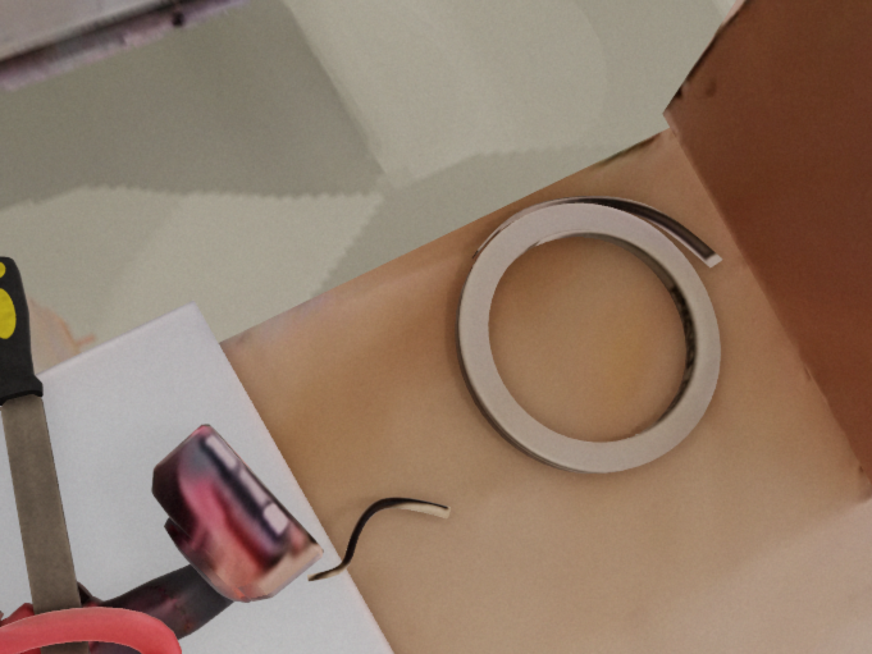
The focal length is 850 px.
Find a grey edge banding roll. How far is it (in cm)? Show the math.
Location: (535, 444)
Edges: (586, 473), (589, 195)
Span in pixels = √((589 - 586)² + (473 - 195)²) = 278 px
Real span ≈ 24.0 cm
Depth = focal length × real span / span in pixels = 850 × 24.0 / 278 = 73.4 cm
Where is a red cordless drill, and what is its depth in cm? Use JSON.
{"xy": [251, 536], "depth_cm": 53.6}
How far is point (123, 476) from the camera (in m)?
0.604
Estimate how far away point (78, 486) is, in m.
0.596
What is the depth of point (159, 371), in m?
0.625
